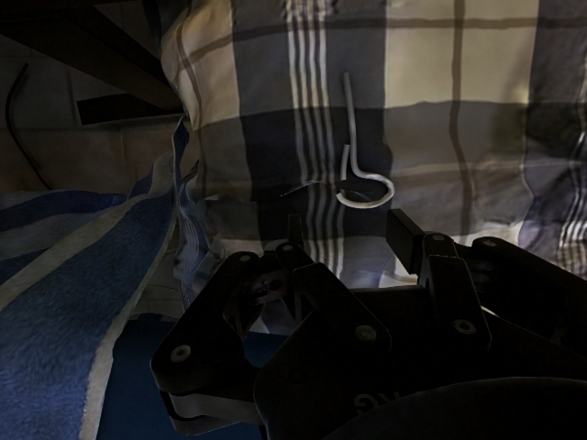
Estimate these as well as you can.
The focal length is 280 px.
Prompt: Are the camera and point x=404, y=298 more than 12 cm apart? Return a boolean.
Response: False

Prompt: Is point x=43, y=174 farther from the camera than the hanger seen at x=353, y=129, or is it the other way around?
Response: Point x=43, y=174.

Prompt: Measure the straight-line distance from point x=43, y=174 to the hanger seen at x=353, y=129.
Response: Roughly 123 cm.

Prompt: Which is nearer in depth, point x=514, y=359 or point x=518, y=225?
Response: Point x=514, y=359.

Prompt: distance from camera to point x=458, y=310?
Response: Roughly 8 cm.

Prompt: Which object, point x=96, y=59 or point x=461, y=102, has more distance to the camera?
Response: Point x=96, y=59.

